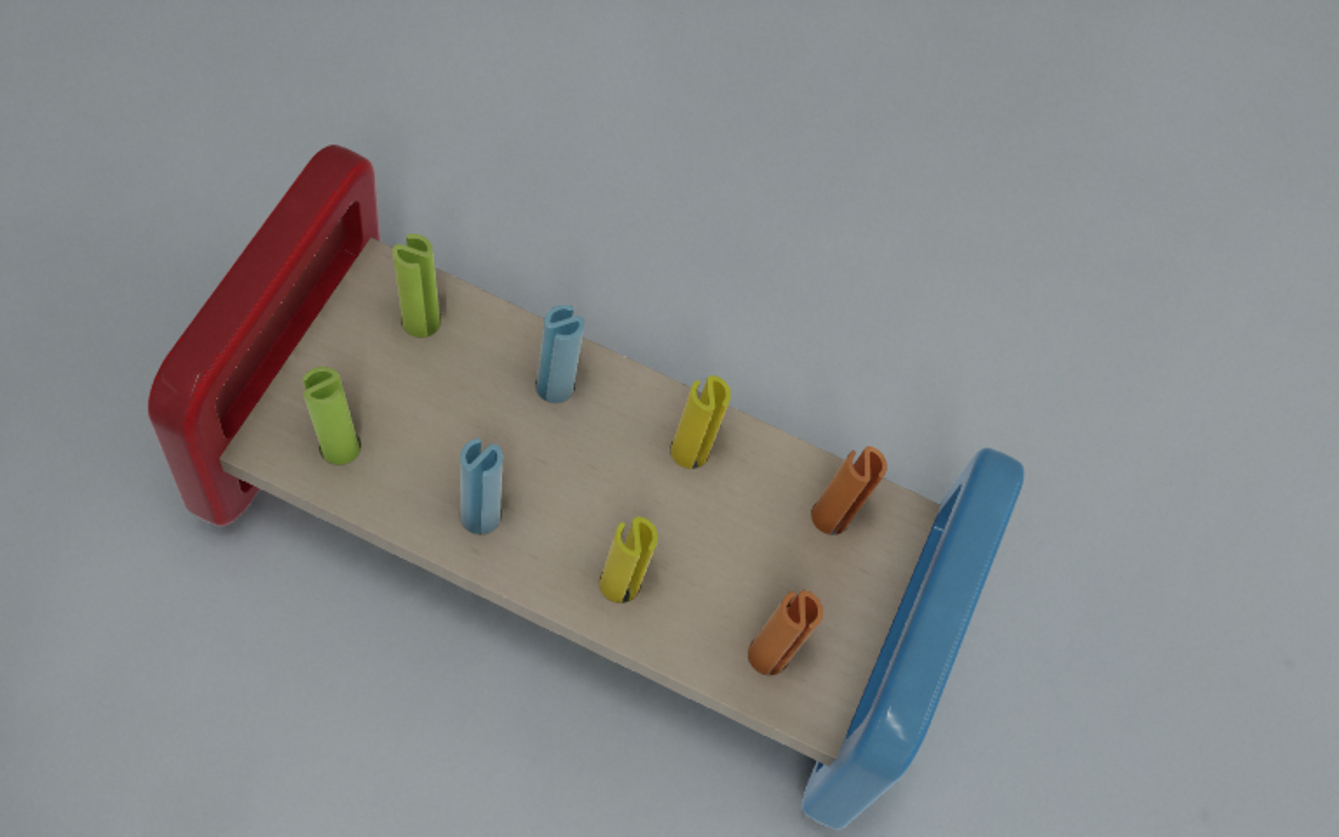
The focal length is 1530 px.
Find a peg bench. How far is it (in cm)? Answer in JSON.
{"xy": [595, 468], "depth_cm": 47.4}
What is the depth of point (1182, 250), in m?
0.61
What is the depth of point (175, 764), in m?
0.47
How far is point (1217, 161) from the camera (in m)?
0.63
